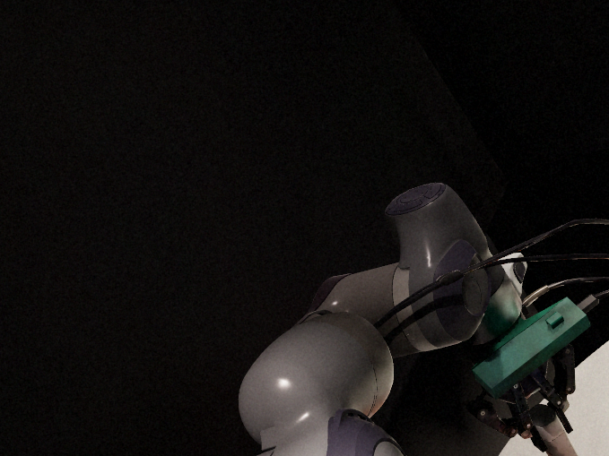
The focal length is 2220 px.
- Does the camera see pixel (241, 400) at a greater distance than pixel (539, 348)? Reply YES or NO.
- NO.
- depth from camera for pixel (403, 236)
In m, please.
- 2.30 m.
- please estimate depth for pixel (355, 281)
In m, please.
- 2.31 m.
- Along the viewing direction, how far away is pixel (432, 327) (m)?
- 2.26 m.
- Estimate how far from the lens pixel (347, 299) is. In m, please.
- 2.30 m.
